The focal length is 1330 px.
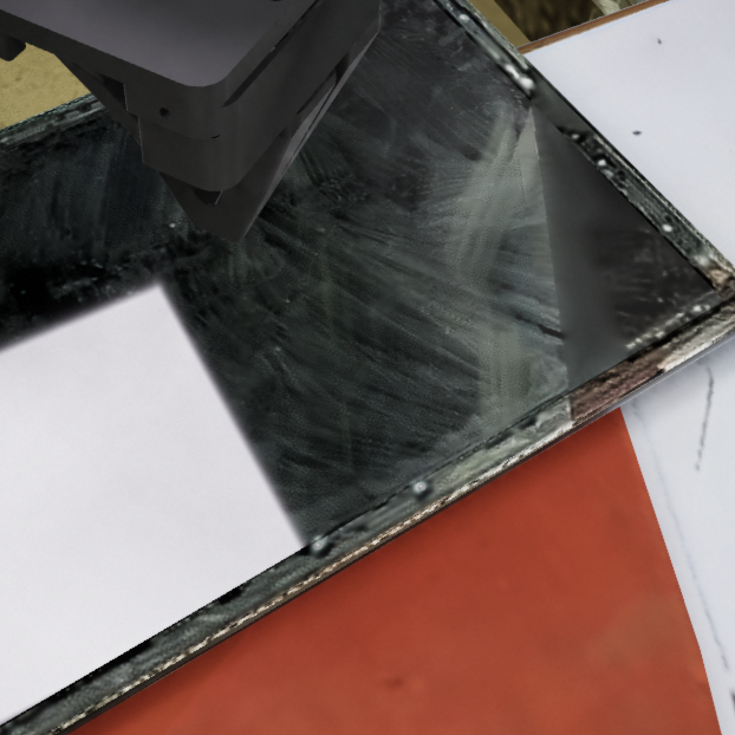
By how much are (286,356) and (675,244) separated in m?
0.122

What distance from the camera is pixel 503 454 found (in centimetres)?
34.9

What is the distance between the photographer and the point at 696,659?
331mm

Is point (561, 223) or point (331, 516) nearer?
point (331, 516)

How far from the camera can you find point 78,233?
14.89 inches

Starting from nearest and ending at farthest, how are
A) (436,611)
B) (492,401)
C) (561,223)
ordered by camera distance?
(436,611) → (492,401) → (561,223)

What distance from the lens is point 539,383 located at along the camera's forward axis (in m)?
0.361

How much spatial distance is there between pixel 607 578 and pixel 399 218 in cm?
12.1

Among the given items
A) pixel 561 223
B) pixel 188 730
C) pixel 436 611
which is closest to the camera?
pixel 188 730

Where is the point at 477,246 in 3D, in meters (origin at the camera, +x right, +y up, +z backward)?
(0.032, 0.035, -0.386)

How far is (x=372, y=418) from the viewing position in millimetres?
351

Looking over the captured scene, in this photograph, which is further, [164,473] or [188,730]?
[164,473]

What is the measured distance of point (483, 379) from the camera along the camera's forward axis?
1.182ft

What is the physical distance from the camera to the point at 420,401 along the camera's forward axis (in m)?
0.355

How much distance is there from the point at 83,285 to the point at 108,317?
0.043ft

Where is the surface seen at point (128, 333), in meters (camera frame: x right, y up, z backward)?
(-0.065, 0.009, -0.360)

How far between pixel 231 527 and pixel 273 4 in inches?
5.26

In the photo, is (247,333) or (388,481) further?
(247,333)

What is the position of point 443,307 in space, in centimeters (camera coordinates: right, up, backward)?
(2.1, 1.7, -37.3)

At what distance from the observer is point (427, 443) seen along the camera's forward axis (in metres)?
0.348

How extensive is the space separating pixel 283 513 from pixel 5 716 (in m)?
0.081

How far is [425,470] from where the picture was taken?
1.127 ft

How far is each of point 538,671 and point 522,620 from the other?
0.044 feet
